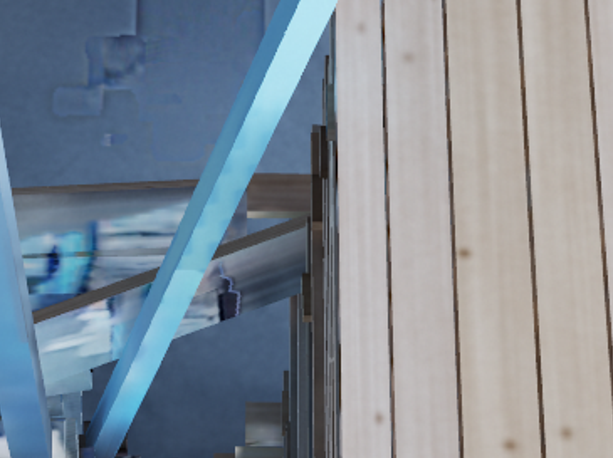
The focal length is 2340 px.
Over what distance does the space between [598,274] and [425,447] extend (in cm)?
21.7

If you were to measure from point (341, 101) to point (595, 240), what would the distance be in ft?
0.823

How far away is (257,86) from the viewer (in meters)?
2.036

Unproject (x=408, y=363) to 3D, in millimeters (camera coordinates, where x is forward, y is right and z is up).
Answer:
(1939, 85, -111)

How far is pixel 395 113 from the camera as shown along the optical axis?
6.693 feet

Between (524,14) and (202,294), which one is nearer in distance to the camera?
(524,14)

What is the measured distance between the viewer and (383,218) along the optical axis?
1994 millimetres

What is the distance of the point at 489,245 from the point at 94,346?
73.0cm

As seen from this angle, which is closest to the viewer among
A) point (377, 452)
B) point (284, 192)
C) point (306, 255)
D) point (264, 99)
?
point (377, 452)

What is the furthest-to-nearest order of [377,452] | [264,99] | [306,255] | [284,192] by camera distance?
[284,192], [306,255], [264,99], [377,452]

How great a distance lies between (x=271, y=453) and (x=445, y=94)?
3.011 feet

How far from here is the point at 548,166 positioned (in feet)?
6.635

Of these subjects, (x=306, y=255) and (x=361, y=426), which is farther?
(x=306, y=255)

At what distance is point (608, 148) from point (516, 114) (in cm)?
8.5

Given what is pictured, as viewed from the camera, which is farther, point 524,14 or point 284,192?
point 284,192

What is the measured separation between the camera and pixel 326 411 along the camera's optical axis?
2140 mm

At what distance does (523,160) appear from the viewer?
6.646 feet

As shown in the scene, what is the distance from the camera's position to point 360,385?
75.90 inches

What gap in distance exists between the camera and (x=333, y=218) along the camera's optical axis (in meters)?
2.056

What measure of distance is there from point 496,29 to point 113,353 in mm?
724

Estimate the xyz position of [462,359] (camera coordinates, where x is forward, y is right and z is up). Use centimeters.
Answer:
(194.3, 12.9, -10.8)

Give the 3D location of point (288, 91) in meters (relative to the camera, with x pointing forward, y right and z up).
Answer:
(2.032, -0.016, 0.120)

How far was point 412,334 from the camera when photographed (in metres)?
1.950
